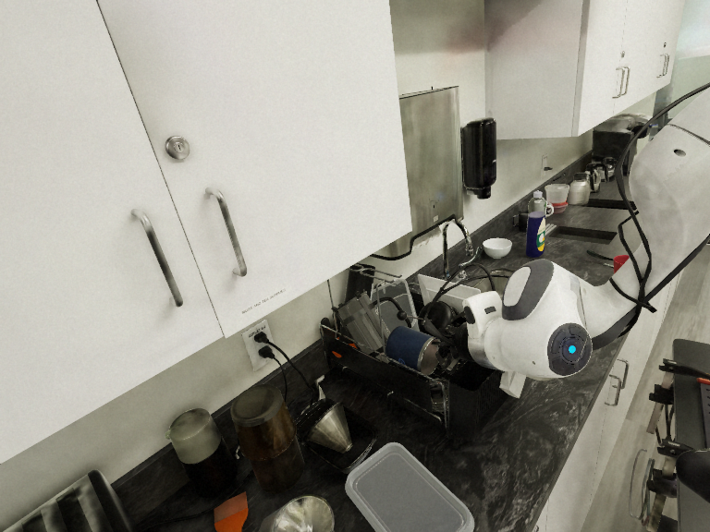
What distance is point (369,372) from the camera at? Answer: 900 mm from the camera.
Checking: how far is point (362,403) from the wall cupboard door at (610,23)? Answer: Estimated: 1516 mm.
how far behind the black dish drying rack at (401,382), depth-wise, is the dish soap bottle at (536,216)? Answer: 596 mm, approximately.
Checking: how far is point (47,35) from my camera right now? Answer: 301 mm.
I want to know how far the wall cupboard door at (610,23) is from the camera. Answer: 1278 mm.
Along the viewing direction, how far away is the silver metal cone at (334,436)? Answer: About 792 mm.
i need the depth for point (362,403) Answer: It's roughly 940 mm from the lens.
